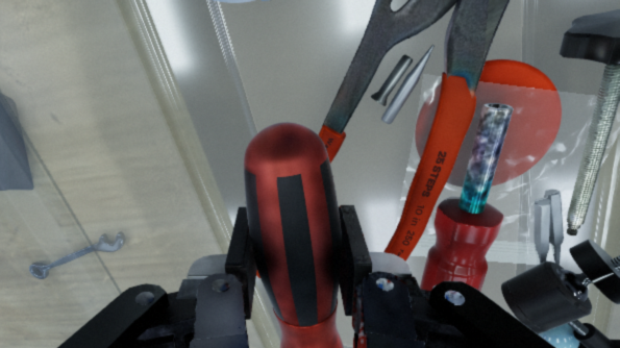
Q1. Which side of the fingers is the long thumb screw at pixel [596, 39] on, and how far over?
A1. 10.1 centimetres to the right

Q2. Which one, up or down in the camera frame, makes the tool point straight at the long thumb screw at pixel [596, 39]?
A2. Up

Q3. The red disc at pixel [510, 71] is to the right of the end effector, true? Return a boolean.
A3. True

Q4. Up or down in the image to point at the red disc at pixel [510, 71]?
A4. Up

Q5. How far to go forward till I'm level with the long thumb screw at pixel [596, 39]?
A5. 0.9 centimetres

